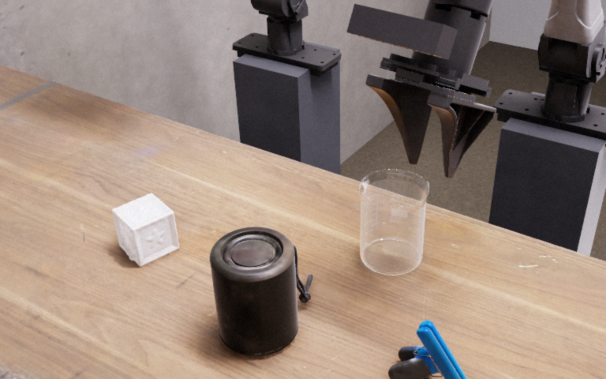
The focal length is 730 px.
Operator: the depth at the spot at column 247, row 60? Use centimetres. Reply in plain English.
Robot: Roughly 130.7 cm.
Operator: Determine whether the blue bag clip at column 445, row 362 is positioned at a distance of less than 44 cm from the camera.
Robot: No.
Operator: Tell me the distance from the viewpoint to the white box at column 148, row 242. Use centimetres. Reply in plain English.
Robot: It's 82.0 cm away.
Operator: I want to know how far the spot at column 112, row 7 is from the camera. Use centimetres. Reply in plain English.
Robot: Roughly 159.1 cm.
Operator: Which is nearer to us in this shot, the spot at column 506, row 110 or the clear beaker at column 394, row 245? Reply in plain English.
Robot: That's the clear beaker at column 394, row 245.
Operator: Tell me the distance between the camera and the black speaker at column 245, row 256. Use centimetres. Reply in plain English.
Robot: 67.7 cm, roughly.
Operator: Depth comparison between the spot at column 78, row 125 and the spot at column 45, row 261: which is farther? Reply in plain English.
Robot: Probably the spot at column 78, row 125.
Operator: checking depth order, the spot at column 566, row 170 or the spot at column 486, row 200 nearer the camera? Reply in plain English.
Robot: The spot at column 566, row 170 is in front.
